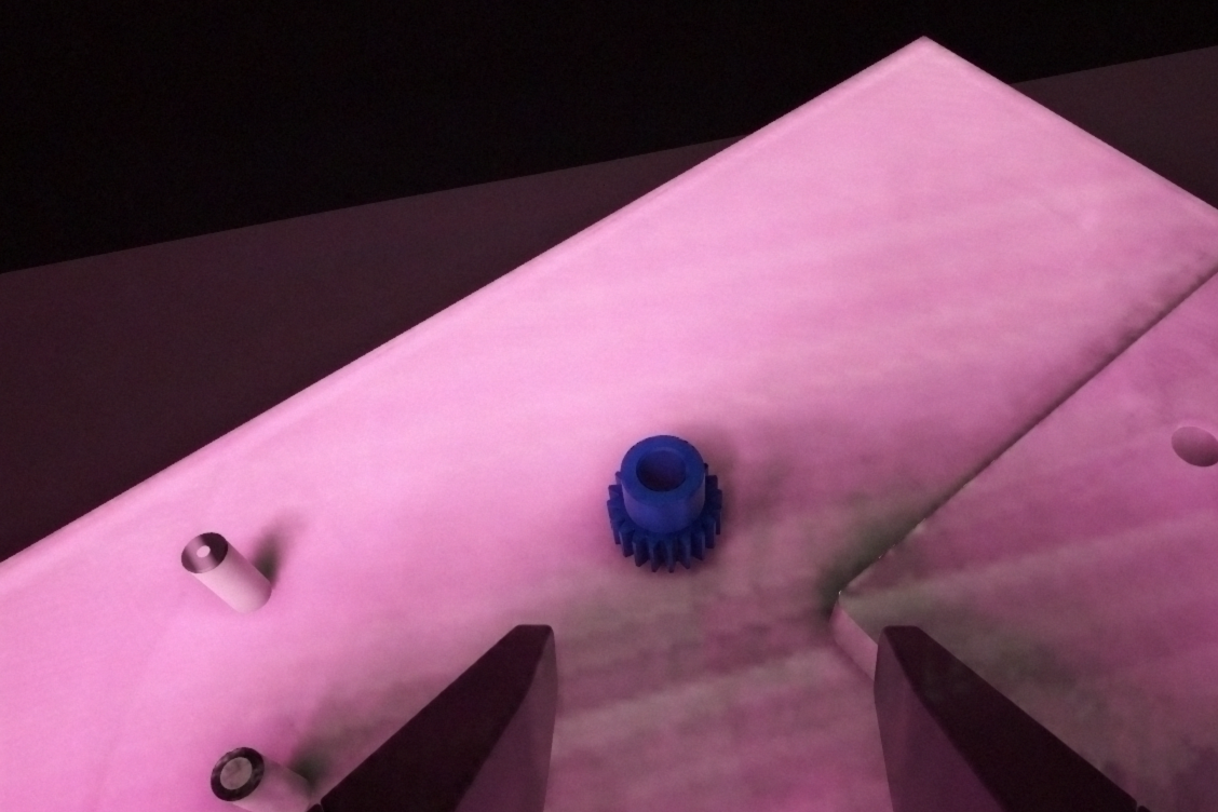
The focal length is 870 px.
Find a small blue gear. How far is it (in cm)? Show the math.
Pixel: (661, 517)
Edges: (607, 501), (721, 506)
Size in pixels = sqrt((721 - 607)**2 + (506 - 501)**2) = 114 px
True size ~ 2.1 cm
Distance = focal length * true size / size in pixels = 870 * 2.1 / 114 = 16.0 cm
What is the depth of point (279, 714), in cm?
15.3
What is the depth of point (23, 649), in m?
0.160
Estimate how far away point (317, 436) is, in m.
0.184
